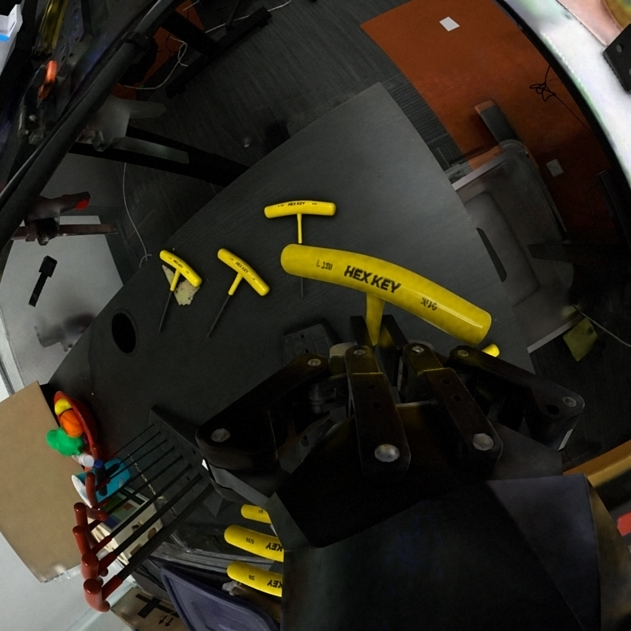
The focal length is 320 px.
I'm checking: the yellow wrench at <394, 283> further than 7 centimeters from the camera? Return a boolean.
True
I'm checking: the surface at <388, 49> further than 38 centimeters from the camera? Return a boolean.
True
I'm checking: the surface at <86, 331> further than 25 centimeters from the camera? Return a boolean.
True
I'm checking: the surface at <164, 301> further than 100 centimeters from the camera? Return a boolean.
False
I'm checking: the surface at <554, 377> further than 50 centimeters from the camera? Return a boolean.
True
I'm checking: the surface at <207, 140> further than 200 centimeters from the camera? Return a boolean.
False
